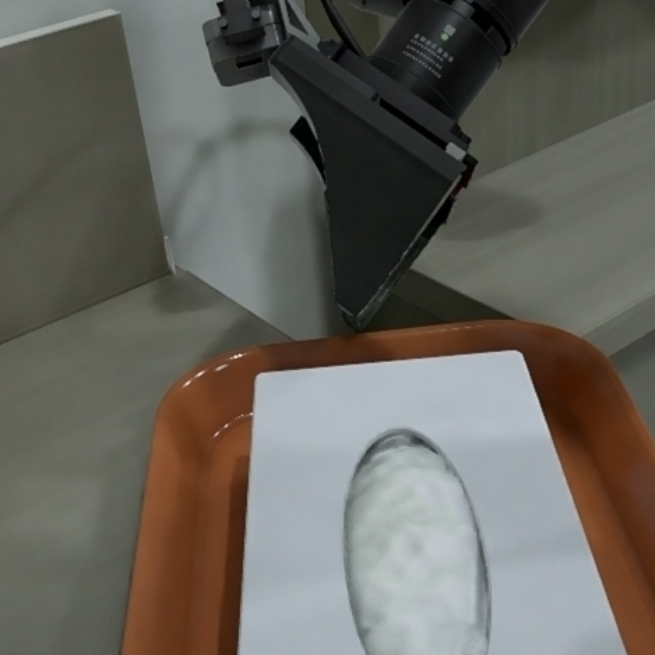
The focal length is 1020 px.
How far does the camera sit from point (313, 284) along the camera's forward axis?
0.828 metres

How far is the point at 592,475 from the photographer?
494 millimetres

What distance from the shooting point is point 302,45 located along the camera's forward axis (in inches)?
17.86

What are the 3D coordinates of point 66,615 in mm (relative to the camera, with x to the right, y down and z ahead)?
(-116, 128, 450)

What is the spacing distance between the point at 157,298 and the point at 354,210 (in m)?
0.267

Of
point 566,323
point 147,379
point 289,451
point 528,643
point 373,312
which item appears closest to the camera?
point 528,643

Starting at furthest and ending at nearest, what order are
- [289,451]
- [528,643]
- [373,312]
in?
[373,312] → [289,451] → [528,643]

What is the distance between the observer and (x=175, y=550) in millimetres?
453

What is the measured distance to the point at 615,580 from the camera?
437 mm

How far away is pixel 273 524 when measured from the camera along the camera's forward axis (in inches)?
15.51

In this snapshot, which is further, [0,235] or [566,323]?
[566,323]

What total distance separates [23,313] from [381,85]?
0.304m

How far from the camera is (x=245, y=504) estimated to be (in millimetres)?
498

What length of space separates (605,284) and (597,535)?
0.944 feet

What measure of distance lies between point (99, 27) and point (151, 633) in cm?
38.1

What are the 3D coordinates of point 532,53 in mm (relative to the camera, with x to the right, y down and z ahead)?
(173, -231, 865)

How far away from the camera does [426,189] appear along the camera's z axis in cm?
44.8

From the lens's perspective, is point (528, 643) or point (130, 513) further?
point (130, 513)

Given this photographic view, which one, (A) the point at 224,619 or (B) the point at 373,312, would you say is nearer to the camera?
(A) the point at 224,619

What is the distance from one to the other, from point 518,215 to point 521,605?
50.5cm

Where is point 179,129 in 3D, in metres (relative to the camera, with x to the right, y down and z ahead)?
(-0.102, -0.137, 0.696)

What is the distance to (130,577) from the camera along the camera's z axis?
1.530 ft

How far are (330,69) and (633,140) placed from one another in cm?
53.9
